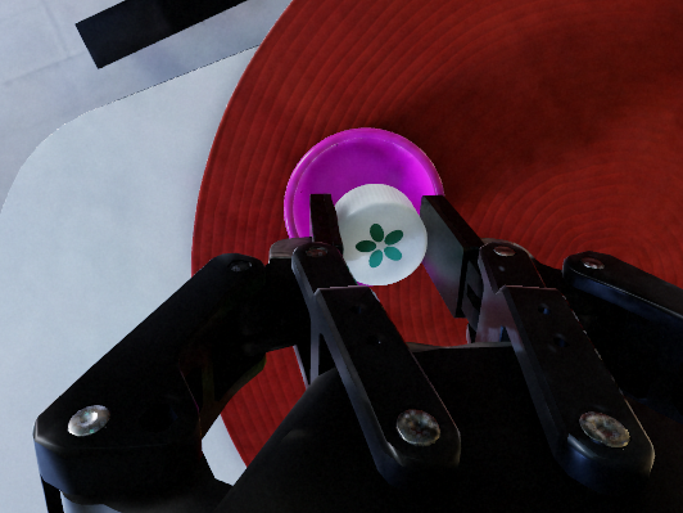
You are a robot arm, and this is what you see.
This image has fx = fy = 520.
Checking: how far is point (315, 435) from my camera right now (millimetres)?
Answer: 83
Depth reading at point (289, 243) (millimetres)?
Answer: 140
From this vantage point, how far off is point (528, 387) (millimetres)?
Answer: 92
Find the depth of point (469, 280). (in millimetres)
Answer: 139
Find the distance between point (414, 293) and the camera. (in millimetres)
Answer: 242
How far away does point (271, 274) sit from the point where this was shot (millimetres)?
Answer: 125
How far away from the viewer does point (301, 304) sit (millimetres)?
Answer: 123
